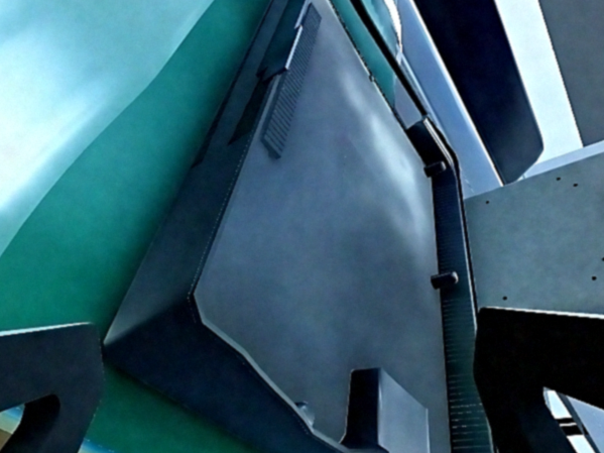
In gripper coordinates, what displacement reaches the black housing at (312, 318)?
0.4 centimetres right, then 6.2 centimetres down, then 14.8 centimetres forward
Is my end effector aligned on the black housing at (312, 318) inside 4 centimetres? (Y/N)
N
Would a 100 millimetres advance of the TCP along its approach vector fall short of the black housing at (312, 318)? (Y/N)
Y
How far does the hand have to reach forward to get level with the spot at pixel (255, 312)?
11.3 centimetres
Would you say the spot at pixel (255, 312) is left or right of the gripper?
left
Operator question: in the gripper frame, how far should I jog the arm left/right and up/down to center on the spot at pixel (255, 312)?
2.2 centimetres left, then 4.3 centimetres down
